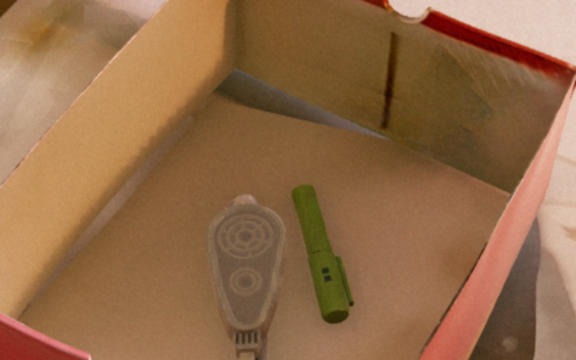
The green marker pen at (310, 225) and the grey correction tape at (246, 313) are 7.9cm apart.
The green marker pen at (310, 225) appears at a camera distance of 73.6cm.
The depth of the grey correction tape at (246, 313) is 67.7cm.
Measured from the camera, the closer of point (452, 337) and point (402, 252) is point (452, 337).
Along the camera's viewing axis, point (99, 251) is 73.9cm out.
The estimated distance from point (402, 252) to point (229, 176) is 10.8cm.
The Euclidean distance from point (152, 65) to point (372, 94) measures 12.8cm.
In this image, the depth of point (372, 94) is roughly 77.7cm.
